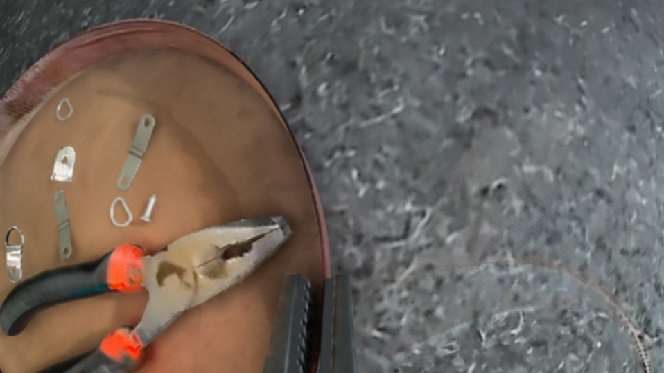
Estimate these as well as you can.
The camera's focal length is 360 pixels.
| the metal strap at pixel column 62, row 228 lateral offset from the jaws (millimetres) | 130 to the left |
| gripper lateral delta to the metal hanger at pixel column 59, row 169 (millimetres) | 136 to the left |
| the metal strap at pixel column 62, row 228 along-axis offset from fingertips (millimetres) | 30 |
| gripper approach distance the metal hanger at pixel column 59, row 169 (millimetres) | 52 |
